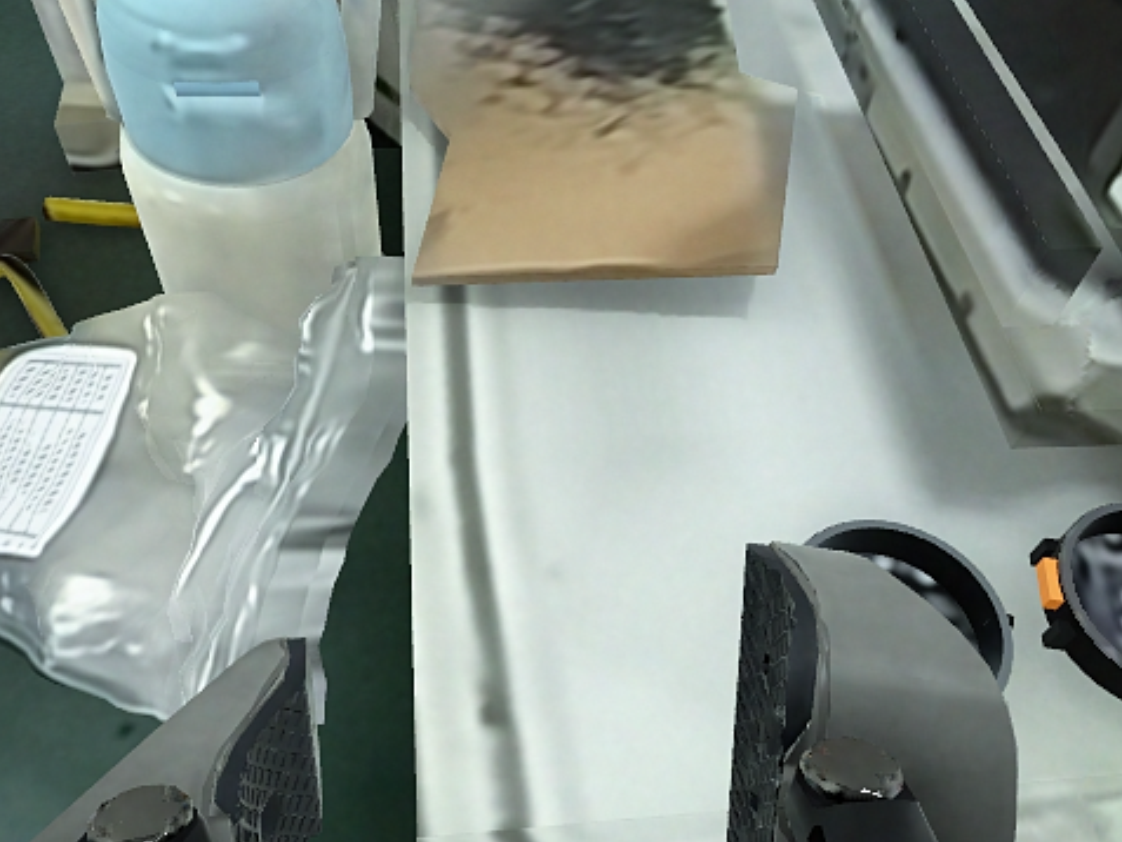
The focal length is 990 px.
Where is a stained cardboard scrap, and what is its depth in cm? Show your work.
Position in the image: (600, 118)
Opposite edges: (425, 113), (794, 108)
Apparent span = sqrt((794 - 425)^2 + (113 - 108)^2) = 369 px
Actual span ≈ 10.8 cm
Depth = focal length * actual span / apparent span = 990 * 10.8 / 369 = 29.0 cm
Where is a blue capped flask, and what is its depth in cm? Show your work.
Position in the image: (325, 205)
Opposite edges: (143, 228), (378, 226)
Apparent span = sqrt((378 - 143)^2 + (228 - 226)^2) = 235 px
Actual span ≈ 7.5 cm
Depth = focal length * actual span / apparent span = 990 * 7.5 / 235 = 31.6 cm
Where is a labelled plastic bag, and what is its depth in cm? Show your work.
Position in the image: (179, 469)
Opposite edges: (79, 691), (188, 292)
Apparent span = sqrt((188 - 79)^2 + (691 - 292)^2) = 414 px
Actual span ≈ 13.0 cm
Depth = focal length * actual span / apparent span = 990 * 13.0 / 414 = 31.1 cm
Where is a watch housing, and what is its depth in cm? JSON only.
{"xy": [1109, 575], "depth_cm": 21.8}
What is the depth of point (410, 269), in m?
0.253
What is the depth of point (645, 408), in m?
0.235
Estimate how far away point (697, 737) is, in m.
0.190
